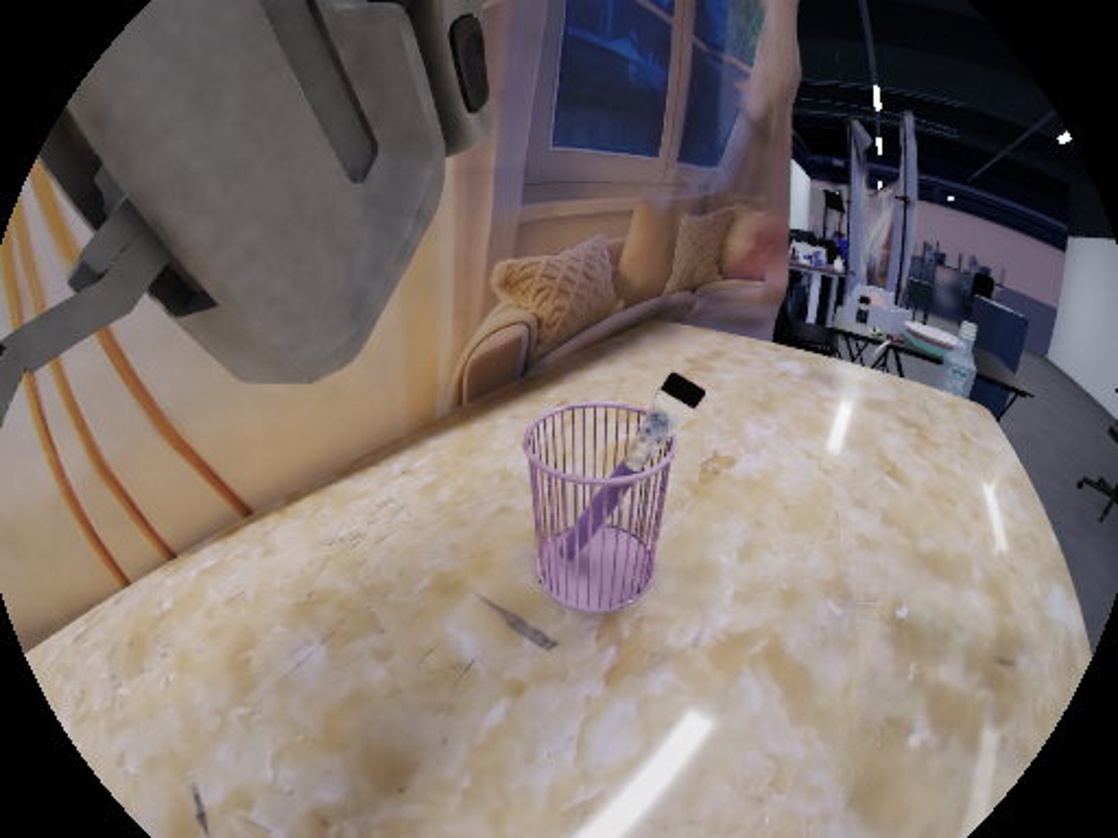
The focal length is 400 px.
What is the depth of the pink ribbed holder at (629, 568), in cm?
23.8
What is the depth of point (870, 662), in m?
0.154
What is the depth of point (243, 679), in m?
0.153
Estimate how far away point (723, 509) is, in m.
0.291
